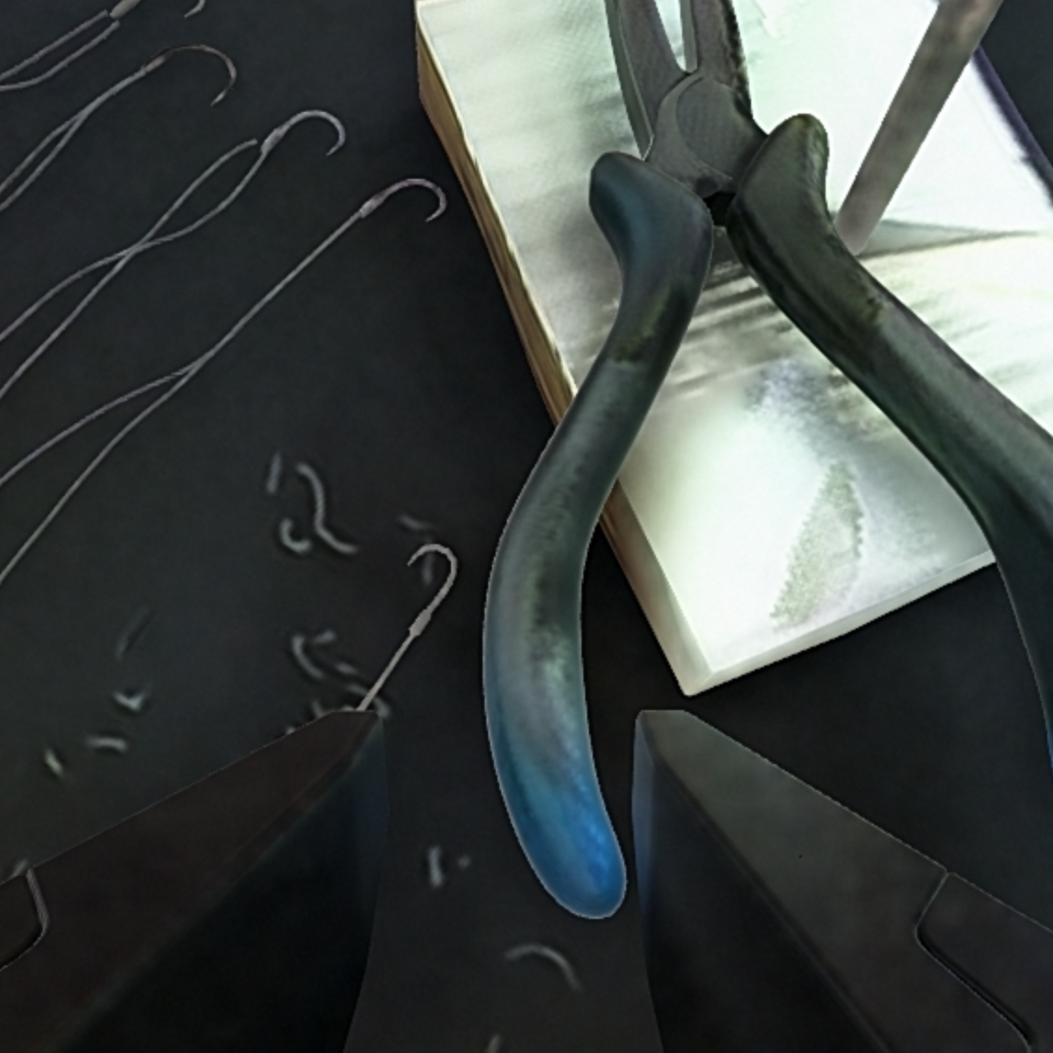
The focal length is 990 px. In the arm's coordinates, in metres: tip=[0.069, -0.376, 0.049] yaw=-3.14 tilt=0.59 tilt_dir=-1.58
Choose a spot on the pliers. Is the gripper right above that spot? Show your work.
Pliers: at (696, 125)
Where the gripper would land: (514, 783)
Error right in the picture ≈ 0.021 m
Error up in the picture ≈ 0.079 m
Picture right, in the arm's axes = (cos(yaw), sin(yaw)) = (cos(-3.14), sin(-3.14)) = (-1.000, -0.002)
Picture up, in the arm's axes = (-sin(yaw), cos(yaw)) = (0.002, -1.000)
Move = error right × picture right + error up × picture up = 0.021 × (-1.000, -0.002) + 0.079 × (0.002, -1.000) = (-0.021, -0.079) m
Goal = tip + move = (0.069, -0.376) + (-0.021, -0.079) = (0.048, -0.455) m
Length of the move = √((-0.021)² + (-0.079)²) = 0.082 m
Lined up (within 0.02 m)? 0.082 ≥ 0.02, so no
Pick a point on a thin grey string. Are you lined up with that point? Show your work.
Thin grey string: at (140, 245)
Where the gripper would land: (514, 783)
Error right in the picture ≈ -0.056 m
Error up in the picture ≈ 0.081 m
Picture right, in the arm's axes = (cos(yaw), sin(yaw)) = (cos(-3.14), sin(-3.14)) = (-1.000, -0.002)
Picture up, in the arm's axes = (-sin(yaw), cos(yaw)) = (0.002, -1.000)
Move = error right × picture right + error up × picture up = -0.056 × (-1.000, -0.002) + 0.081 × (0.002, -1.000) = (0.056, -0.081) m
Goal = tip + move = (0.069, -0.376) + (0.056, -0.081) = (0.125, -0.457) m
Length of the move = √(0.056² + (-0.081)²) = 0.098 m
Lined up (within 0.02 m)? 0.098 ≥ 0.02, so no
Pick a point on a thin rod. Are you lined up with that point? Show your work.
Thin rod: at (943, 62)
Where the gripper would land: (514, 783)
Error right in the picture ≈ 0.040 m
Error up in the picture ≈ 0.067 m
Picture right, in the arm's axes = (cos(yaw), sin(yaw)) = (cos(-3.14), sin(-3.14)) = (-1.000, -0.002)
Picture up, in the arm's axes = (-sin(yaw), cos(yaw)) = (0.002, -1.000)
Move = error right × picture right + error up × picture up = 0.040 × (-1.000, -0.002) + 0.067 × (0.002, -1.000) = (-0.040, -0.067) m
Goal = tip + move = (0.069, -0.376) + (-0.040, -0.067) = (0.029, -0.443) m
Length of the move = √((-0.040)² + (-0.067)²) = 0.078 m
Lined up (within 0.02 m)? 0.078 ≥ 0.02, so no
